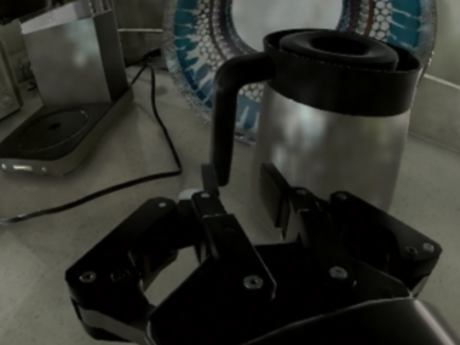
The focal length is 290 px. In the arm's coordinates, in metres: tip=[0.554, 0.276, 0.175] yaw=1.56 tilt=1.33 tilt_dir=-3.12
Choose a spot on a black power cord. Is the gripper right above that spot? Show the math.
Black power cord: pixel (159, 176)
Spot straight below the gripper: (234, 280)
Error right in the picture: about -0.066 m
Error up in the picture: about 0.118 m
Picture right, in the arm's axes = (cos(yaw), sin(yaw)) = (cos(1.56), sin(1.56)) = (0.011, 1.000)
Picture up, in the arm's axes = (-sin(yaw), cos(yaw)) = (-1.000, 0.011)
Move = error right * picture right + error up * picture up = -0.066 * (0.011, 1.000) + 0.118 * (-1.000, 0.011) = (-0.119, -0.065) m
Goal = tip + move = (0.554, 0.276) + (-0.119, -0.065) = (0.435, 0.211) m
Length of the move = sqrt((-0.119)^2 + (-0.065)^2) = 0.136 m
Lined up (within 0.02 m)? 0.136 >= 0.02, so no
